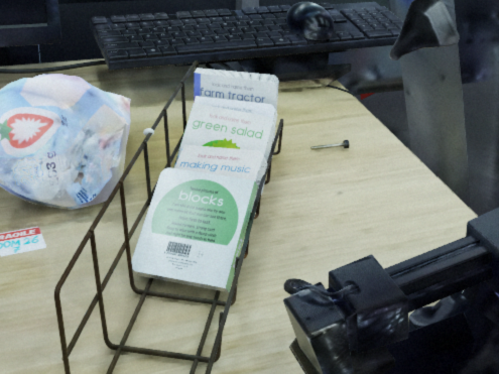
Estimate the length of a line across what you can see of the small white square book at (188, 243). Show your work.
Physical size ~ 10.2 cm
Endpoints: (178, 283), (208, 173)
Apparent size = sqrt((208 - 178)**2 + (283 - 173)**2) = 114 px
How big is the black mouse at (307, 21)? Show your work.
Physical size ~ 6.6 cm
Endpoints: (286, 21), (333, 21)
Apparent size = 333 - 286 = 47 px
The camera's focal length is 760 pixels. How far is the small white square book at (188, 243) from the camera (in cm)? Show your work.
Distance from the camera = focal length * physical size / apparent size = 760 * 10.2 / 114 = 68.0 cm
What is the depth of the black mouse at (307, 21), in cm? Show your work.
Distance from the camera = focal length * physical size / apparent size = 760 * 6.6 / 47 = 106.7 cm
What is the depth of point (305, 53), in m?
1.038
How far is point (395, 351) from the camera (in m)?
0.530
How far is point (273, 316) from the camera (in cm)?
64.3
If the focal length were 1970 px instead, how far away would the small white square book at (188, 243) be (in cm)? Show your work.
Distance from the camera = focal length * physical size / apparent size = 1970 * 10.2 / 114 = 176.3 cm
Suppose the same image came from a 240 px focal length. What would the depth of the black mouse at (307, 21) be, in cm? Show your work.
Distance from the camera = focal length * physical size / apparent size = 240 * 6.6 / 47 = 33.7 cm
